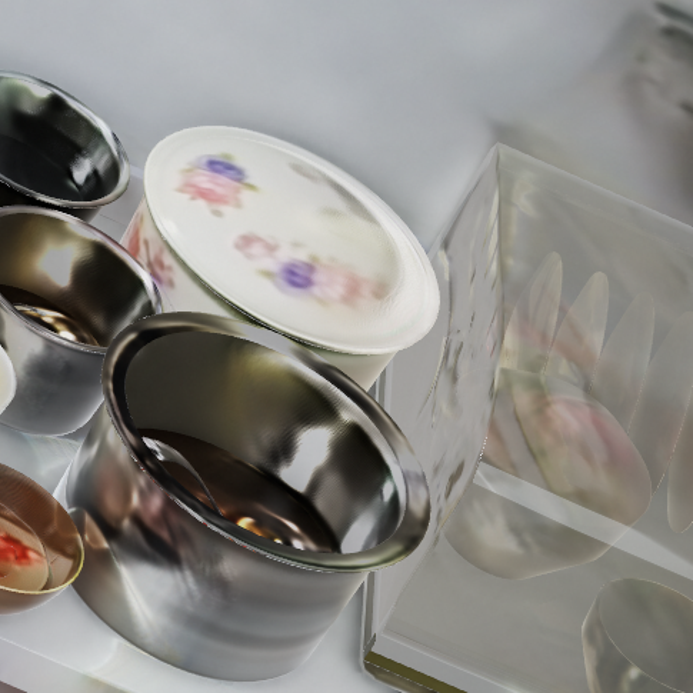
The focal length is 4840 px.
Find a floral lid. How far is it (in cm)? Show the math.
Pixel: (232, 200)
Opposite edges: (148, 154), (432, 325)
Size in pixels = √((432 - 148)² + (325 - 154)²) = 332 px
Actual size ≈ 26.8 cm
Distance from the camera = focal length × actual size / size in pixels = 4840 × 26.8 / 332 = 390.7 cm
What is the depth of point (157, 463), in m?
3.60
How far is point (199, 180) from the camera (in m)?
3.91
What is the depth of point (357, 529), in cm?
377.5
